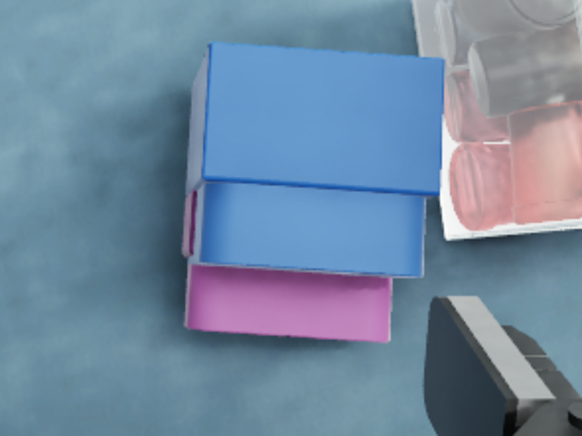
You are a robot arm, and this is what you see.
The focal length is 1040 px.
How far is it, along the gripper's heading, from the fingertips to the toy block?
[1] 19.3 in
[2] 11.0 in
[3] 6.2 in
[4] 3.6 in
4
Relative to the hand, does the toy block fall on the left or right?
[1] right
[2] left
1
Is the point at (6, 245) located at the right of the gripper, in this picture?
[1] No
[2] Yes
1
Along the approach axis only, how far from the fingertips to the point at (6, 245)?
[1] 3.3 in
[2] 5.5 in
2
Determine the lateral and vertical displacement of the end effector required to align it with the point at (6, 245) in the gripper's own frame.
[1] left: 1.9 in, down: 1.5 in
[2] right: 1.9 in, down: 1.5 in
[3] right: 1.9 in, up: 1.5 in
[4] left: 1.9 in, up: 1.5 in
1
